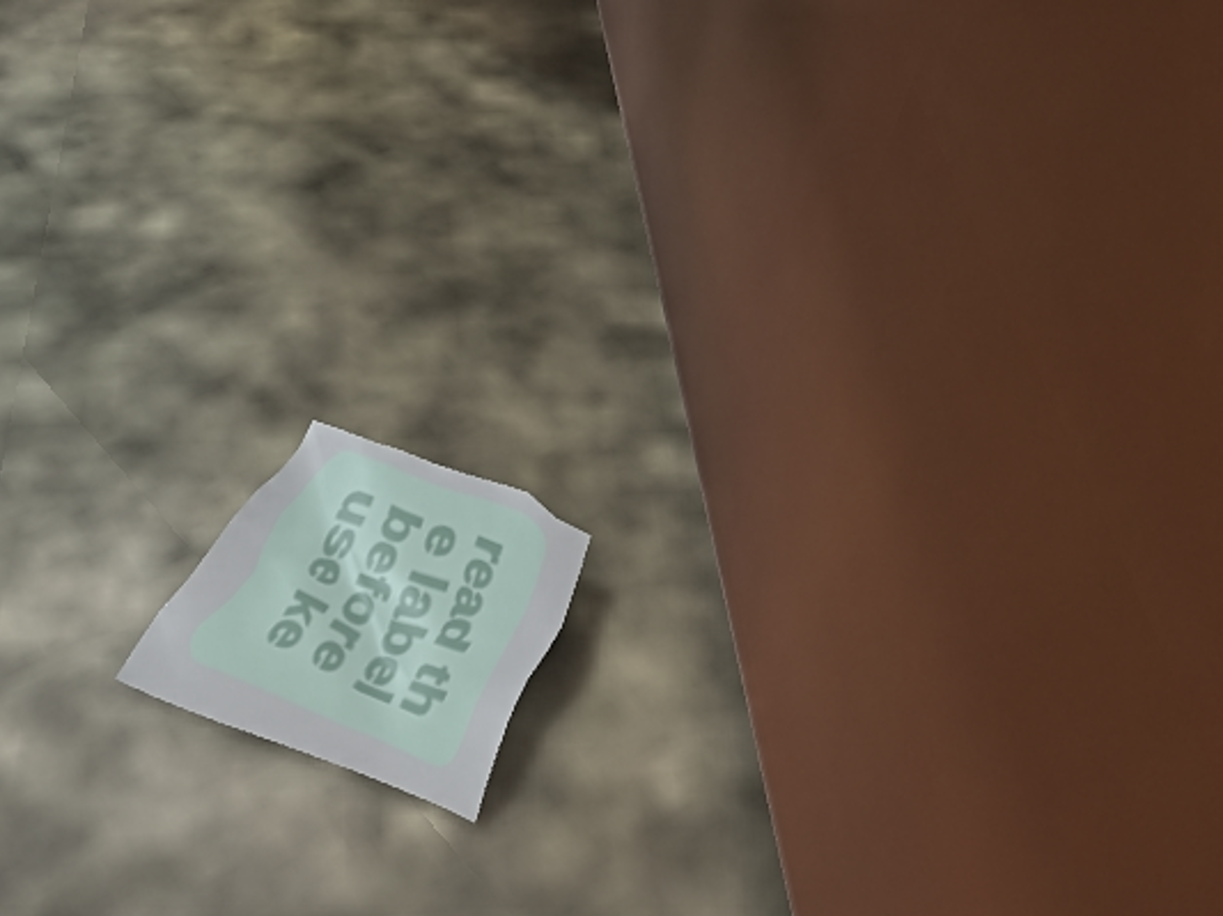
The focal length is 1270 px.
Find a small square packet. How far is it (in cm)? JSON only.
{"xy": [386, 584], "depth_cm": 15.2}
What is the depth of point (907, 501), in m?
0.10
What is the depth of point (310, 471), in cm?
16.4
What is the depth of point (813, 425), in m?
0.12
